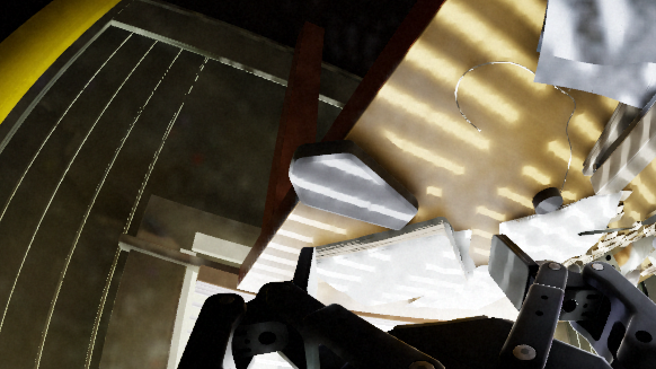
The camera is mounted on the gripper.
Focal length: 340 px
sideways move needed to align with the small grey box @ (x=610, y=166)?
(A) 7.3 inches left (B) 7.3 inches right
Answer: (B)
Would moving the gripper 2.4 inches in its pointing direction leave it still before the small black cylinder?
(A) No (B) Yes
Answer: (B)
is the gripper right of the small black cylinder
(A) Yes (B) No
Answer: (B)
